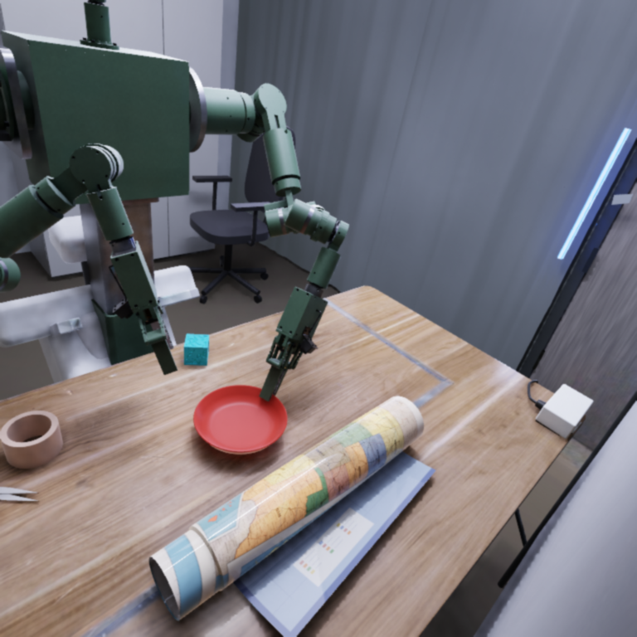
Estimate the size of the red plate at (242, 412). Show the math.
Real size: about 17.1 cm
Edge pixels: (193, 419), (287, 419)
Size in pixels = 287 - 193 = 94 px
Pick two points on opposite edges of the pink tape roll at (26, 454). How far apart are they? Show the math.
Real size: about 9.1 cm
Edge pixels: (24, 413), (38, 466)
Size in pixels = sqrt((38 - 24)^2 + (466 - 413)^2) = 55 px
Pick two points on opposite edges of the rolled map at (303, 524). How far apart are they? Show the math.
Real size: about 17.4 cm
Edge pixels: (270, 474), (341, 582)
Size in pixels = sqrt((341 - 270)^2 + (582 - 474)^2) = 129 px
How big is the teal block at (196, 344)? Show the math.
Real size: about 6.9 cm
Edge pixels: (196, 334), (196, 364)
Size in pixels = 364 - 334 = 30 px
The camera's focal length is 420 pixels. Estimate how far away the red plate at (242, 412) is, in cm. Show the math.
Depth = focal length * real size / size in pixels = 420 * 17.1 / 94 = 76.4 cm
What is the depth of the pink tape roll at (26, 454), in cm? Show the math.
Depth = focal length * real size / size in pixels = 420 * 9.1 / 55 = 69.5 cm
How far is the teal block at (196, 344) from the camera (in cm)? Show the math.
Depth = focal length * real size / size in pixels = 420 * 6.9 / 30 = 96.6 cm
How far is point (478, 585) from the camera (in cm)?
151.1
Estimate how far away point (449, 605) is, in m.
1.438
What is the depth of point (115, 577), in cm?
56.2
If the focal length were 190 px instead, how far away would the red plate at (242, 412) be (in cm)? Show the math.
Depth = focal length * real size / size in pixels = 190 * 17.1 / 94 = 34.6 cm
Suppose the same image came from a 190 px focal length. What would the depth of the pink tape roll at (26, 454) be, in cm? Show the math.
Depth = focal length * real size / size in pixels = 190 * 9.1 / 55 = 31.4 cm
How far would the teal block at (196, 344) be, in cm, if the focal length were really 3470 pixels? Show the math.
Depth = focal length * real size / size in pixels = 3470 * 6.9 / 30 = 798.1 cm
